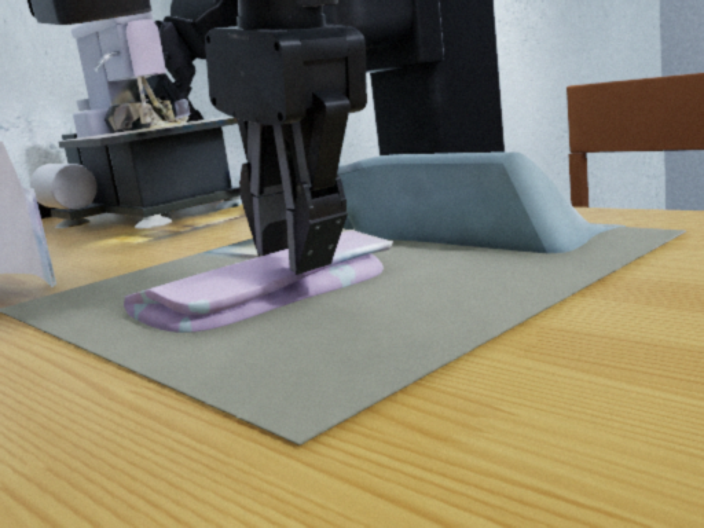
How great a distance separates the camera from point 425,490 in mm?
226

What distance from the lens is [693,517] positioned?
7.73 inches

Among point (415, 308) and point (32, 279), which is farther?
point (32, 279)

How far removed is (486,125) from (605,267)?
0.813 m

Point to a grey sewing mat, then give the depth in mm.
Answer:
(486, 294), 402 mm

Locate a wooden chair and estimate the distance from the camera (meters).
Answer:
[668, 109], 1.563 meters

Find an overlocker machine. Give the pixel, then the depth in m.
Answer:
(107,156), 0.839 m

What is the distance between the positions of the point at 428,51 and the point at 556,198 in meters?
0.640

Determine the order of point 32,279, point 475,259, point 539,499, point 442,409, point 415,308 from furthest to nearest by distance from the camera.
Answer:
1. point 32,279
2. point 475,259
3. point 415,308
4. point 442,409
5. point 539,499

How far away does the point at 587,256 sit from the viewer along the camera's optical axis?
452 millimetres

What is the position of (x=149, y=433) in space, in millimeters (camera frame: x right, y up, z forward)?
(-83, -70, 291)

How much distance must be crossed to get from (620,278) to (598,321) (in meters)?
0.072

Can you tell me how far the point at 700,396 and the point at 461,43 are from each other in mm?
963

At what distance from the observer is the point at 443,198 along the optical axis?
51.8 centimetres

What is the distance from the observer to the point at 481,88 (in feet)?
3.878

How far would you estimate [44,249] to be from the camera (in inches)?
22.29

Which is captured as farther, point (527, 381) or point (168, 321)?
point (168, 321)

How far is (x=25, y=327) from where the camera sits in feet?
1.536

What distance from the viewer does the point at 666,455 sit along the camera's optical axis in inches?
8.95

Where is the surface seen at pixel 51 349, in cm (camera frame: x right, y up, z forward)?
(-17.6, -5.0, 41.6)
